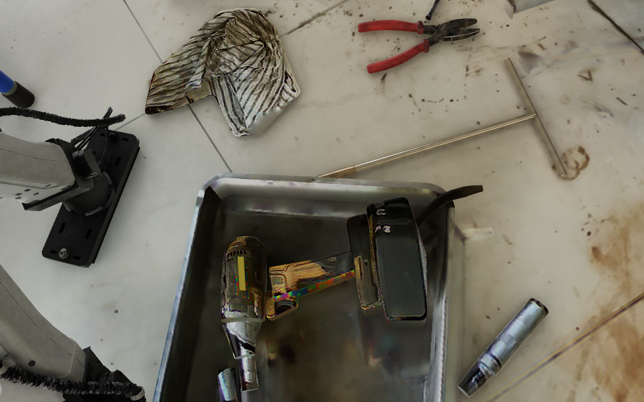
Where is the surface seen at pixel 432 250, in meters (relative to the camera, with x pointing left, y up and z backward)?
(-0.142, -0.064, -0.729)

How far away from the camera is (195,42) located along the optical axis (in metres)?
0.870

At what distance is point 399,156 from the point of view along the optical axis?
0.774 metres

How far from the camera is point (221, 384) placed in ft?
2.231

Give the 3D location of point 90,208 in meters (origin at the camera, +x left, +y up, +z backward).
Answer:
(0.310, -0.010, -0.756)

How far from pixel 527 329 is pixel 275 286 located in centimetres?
30.1

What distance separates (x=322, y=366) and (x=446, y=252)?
8.07 inches

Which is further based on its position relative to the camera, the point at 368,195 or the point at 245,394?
the point at 368,195

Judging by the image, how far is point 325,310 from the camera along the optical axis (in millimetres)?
717

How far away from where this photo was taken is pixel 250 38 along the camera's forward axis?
34.01 inches

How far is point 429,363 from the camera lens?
67.5 cm

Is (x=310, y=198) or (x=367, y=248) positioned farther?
(x=310, y=198)

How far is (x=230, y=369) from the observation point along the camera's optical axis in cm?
68.6

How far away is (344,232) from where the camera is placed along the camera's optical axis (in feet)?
2.466

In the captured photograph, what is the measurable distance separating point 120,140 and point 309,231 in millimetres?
307

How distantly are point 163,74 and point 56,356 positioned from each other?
0.523 meters

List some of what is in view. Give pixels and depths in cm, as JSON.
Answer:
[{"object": "short silver cylinder", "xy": [228, 394], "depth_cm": 67.3}, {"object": "cordless drill", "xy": [383, 230], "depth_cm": 66.5}, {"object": "red handled pliers", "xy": [447, 35], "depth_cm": 83.3}, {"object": "striped cloth rag", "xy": [221, 51], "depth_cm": 85.7}, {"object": "shiny blue-grey cylinder", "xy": [483, 367], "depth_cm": 65.4}]

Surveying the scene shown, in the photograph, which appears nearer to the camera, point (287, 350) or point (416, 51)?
point (287, 350)
